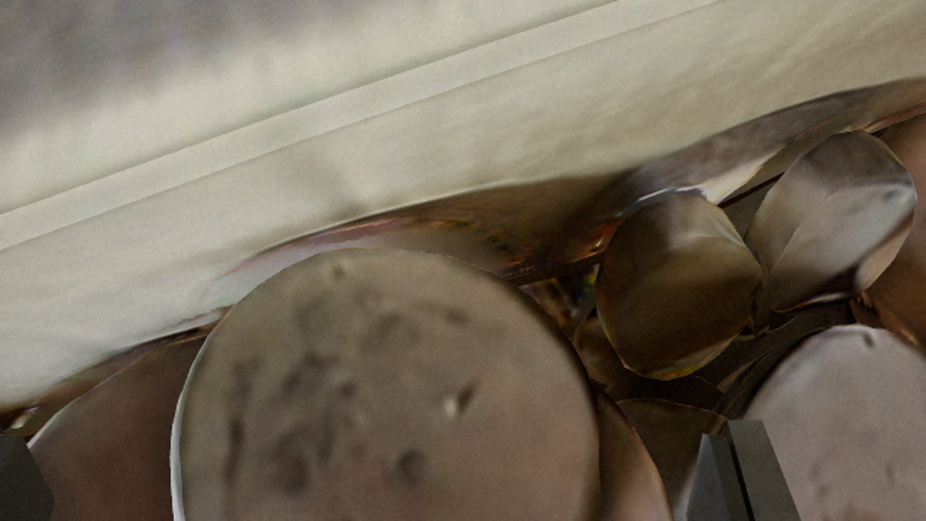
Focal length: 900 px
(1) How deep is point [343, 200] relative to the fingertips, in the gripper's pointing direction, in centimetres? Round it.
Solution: 3 cm
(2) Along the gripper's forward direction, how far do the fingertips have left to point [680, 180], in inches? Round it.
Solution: 3 in
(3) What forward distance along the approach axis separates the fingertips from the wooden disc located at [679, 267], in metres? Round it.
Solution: 0.06 m
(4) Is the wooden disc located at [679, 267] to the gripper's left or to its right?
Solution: right
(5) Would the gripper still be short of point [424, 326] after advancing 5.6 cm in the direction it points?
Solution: no
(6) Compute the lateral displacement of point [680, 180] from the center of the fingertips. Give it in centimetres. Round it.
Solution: right: 5 cm
